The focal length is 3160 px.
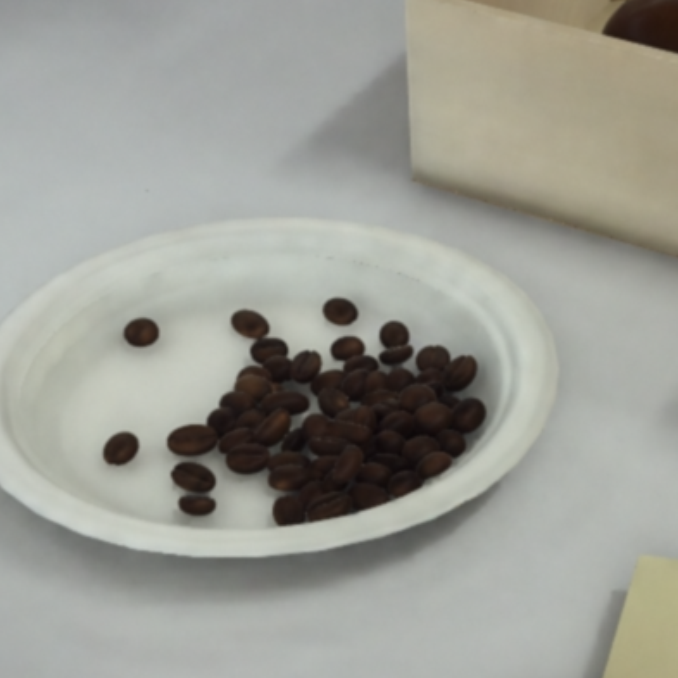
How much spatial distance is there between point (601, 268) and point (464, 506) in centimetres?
11.2

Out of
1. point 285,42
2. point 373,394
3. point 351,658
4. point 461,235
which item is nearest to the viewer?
point 351,658

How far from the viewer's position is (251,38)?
0.986 meters

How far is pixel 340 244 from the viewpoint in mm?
861

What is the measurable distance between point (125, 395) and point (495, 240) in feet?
0.400

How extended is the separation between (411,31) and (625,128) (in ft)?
0.225

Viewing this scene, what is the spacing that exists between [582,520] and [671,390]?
59 millimetres

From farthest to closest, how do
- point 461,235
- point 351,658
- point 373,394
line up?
point 461,235, point 373,394, point 351,658

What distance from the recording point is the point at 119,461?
0.800 meters

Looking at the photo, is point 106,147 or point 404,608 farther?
point 106,147

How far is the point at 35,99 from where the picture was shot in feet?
3.157

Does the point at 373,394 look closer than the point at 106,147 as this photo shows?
Yes

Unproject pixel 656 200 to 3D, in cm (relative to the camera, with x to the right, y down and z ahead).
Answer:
(8.7, -3.8, 86.5)

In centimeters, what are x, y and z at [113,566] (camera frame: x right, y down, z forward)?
(-5.5, 5.6, 77.3)

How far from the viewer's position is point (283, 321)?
0.852m

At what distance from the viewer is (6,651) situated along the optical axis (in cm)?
74.9

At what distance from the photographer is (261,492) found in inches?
31.11

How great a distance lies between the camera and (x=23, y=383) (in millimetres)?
819

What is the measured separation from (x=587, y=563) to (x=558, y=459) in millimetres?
42

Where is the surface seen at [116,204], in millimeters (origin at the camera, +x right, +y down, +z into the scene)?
(-64, -39, 910)

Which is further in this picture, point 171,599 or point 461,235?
point 461,235

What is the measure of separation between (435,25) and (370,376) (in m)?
0.114

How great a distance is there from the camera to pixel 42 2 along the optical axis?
1013 mm
